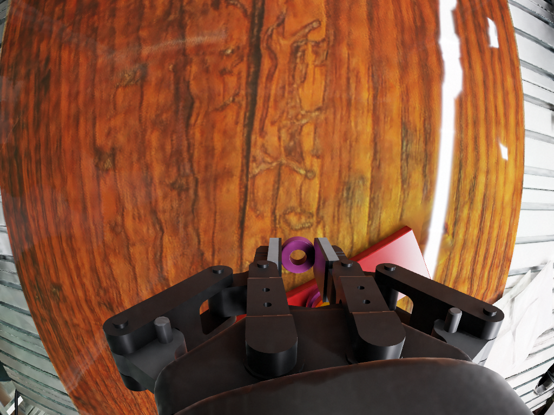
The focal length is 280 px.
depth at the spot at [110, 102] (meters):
0.211
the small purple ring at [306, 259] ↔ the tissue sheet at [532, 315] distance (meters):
0.346
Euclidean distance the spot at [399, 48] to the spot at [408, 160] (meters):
0.099
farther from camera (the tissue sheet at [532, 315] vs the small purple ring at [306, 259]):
tissue sheet
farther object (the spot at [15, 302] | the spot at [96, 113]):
spot at [15, 302]
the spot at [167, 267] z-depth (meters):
0.241
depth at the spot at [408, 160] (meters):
0.221
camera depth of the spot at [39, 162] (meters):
0.221
